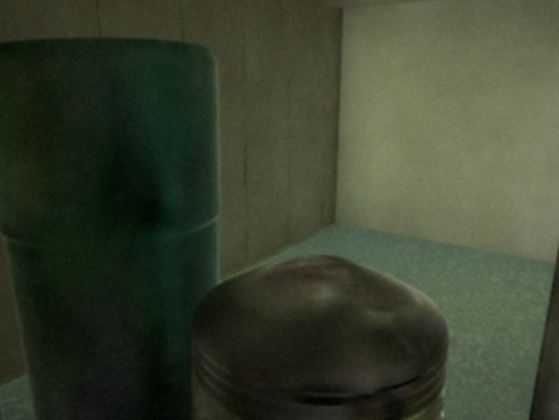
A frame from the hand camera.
In this photo, does the spot at 188,332 lie less than 40 centimeters from the point the shot was taken from? Return a boolean.
true

How far is the spot at 248,174 from me, looking through this camera?
51.4 centimeters

Given 100 centimeters, is the spot at 505,160 nearer the camera than that? Return a boolean.
true

Range to the spot at 275,153?
54.8 centimeters

Less than 40 centimeters from the camera: is that where the spot at 475,3 is? Return a boolean.
false

Kindly provide the distance between the spot at 475,3 and the spot at 248,174.
30.5 centimeters

How far away from the viewer does the spot at 127,117 sit?
15.7 centimeters

If I drew a straight line from the spot at 505,160 to the spot at 293,316, how long would it be?
50.7 centimeters

